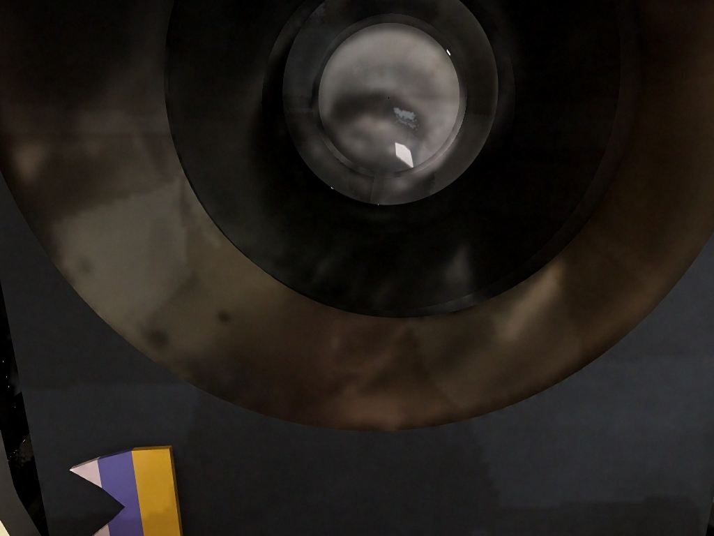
Q: distance between pixel [434, 440] and pixel [257, 235] (millimeters)?
Answer:
about 42 millimetres
Quick sanity check: pixel [431, 213] more than 200 millimetres out from the camera?
Answer:
no
How distant is pixel [464, 280] from pixel [19, 28] (millimeters)?
Answer:
about 66 millimetres
Say the depth of pixel [257, 235]. Measure in millimeters.
Answer:
about 72 millimetres
What distance is pixel [434, 440] from the camera at (millimeters)?
Answer:
about 57 millimetres
Which of the two, pixel [19, 28] or pixel [296, 161], is further from the camera?
Answer:
pixel [296, 161]
Kindly provide the distance between pixel [377, 31] and pixel [431, 213]. Measure in millimeters.
Answer:
about 32 millimetres
